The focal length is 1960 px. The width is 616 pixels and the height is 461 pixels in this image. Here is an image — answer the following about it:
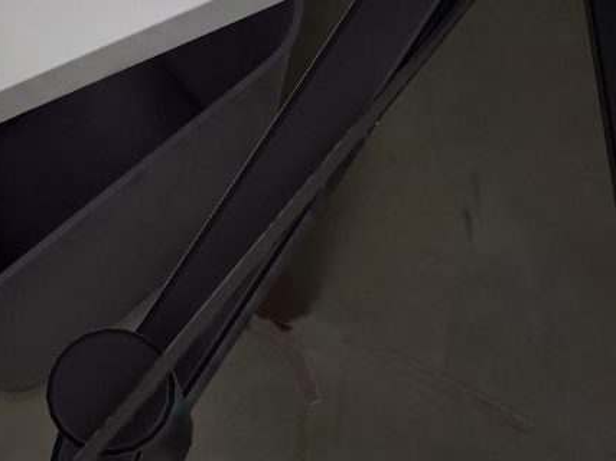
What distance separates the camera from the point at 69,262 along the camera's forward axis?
1.20 m

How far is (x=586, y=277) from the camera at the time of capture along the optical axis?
1504 millimetres

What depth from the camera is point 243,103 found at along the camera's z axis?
116.9cm

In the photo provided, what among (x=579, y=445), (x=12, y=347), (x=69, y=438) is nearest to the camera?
(x=69, y=438)

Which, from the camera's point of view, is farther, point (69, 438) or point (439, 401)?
point (439, 401)

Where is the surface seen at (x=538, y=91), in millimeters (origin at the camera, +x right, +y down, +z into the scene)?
(182, -110, 1543)

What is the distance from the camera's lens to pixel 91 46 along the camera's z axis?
0.77 metres

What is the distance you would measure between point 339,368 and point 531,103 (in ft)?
0.86

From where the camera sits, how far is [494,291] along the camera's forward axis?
1.50m

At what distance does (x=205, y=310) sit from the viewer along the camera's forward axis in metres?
0.45

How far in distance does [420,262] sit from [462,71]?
0.16 m

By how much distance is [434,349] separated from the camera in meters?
1.49

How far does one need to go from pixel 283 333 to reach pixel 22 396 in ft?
0.67

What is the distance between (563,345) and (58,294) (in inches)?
16.92

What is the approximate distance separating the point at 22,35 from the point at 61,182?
2.504 ft

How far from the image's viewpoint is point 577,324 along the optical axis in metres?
1.49

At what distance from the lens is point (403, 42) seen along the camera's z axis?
19.84 inches

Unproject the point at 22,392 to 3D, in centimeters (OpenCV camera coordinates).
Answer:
(-21.7, 12.3, 148.5)

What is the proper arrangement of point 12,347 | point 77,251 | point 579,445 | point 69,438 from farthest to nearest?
1. point 579,445
2. point 12,347
3. point 77,251
4. point 69,438

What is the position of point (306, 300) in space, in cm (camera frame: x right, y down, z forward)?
(-0.1, 5.4, 150.1)

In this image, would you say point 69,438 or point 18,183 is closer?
point 69,438

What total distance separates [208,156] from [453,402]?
0.35 m
